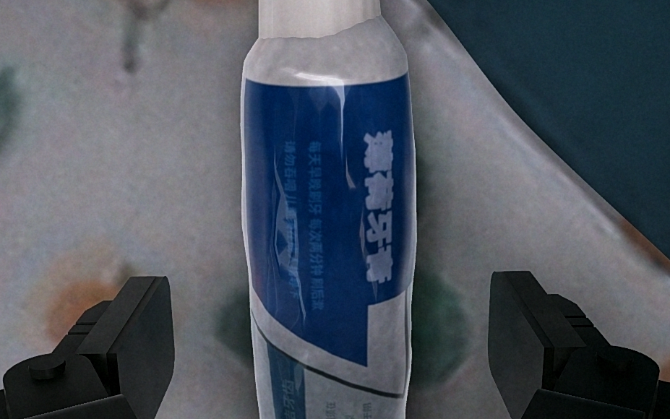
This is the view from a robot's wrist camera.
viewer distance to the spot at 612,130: 18.9 cm
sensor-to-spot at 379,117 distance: 15.1 cm
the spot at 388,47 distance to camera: 15.2 cm
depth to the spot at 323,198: 15.5 cm
